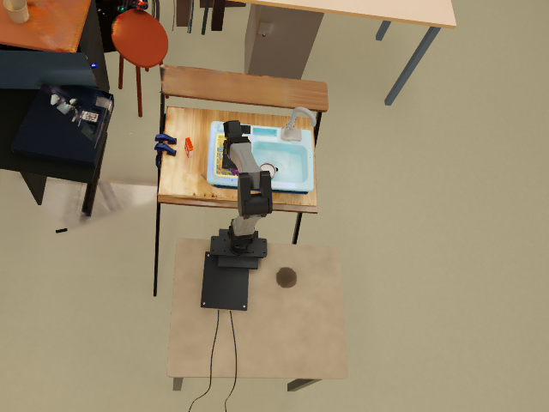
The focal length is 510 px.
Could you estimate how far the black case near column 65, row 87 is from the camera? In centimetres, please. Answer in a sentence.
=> The depth at the black case near column 65, row 87 is 202 cm.
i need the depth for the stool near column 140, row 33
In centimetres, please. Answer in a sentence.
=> Looking through the camera, the stool near column 140, row 33 is about 251 cm away.
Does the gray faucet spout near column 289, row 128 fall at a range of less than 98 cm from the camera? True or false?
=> False
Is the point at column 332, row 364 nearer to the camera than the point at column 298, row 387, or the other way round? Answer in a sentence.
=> In this photo, of the point at column 298, row 387 and the point at column 332, row 364, the one closer to the camera is the point at column 332, row 364.
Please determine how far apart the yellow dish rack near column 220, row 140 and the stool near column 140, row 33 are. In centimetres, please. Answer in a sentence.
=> The yellow dish rack near column 220, row 140 and the stool near column 140, row 33 are 98 cm apart.
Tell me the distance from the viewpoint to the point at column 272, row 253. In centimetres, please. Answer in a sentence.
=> The depth at the point at column 272, row 253 is 186 cm.
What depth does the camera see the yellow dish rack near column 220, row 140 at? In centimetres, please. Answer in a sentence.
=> The image puts the yellow dish rack near column 220, row 140 at a depth of 189 cm.
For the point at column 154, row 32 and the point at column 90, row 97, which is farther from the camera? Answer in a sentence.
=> Between the point at column 154, row 32 and the point at column 90, row 97, the more distant from the lens is the point at column 154, row 32.
